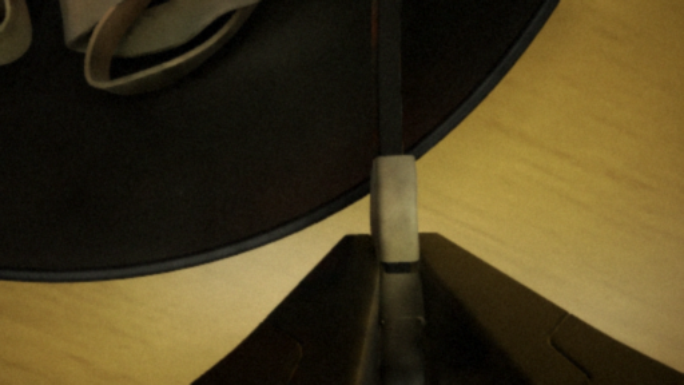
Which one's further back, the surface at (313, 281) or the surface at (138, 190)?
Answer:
surface at (138, 190)
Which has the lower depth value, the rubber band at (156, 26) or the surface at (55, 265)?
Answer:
surface at (55, 265)
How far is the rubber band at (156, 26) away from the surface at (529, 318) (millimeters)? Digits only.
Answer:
109
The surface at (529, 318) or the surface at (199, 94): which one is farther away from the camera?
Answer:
surface at (199, 94)
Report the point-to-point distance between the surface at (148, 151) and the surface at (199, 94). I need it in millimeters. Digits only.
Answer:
18
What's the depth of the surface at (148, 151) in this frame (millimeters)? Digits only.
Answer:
153
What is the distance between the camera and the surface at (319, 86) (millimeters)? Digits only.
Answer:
151
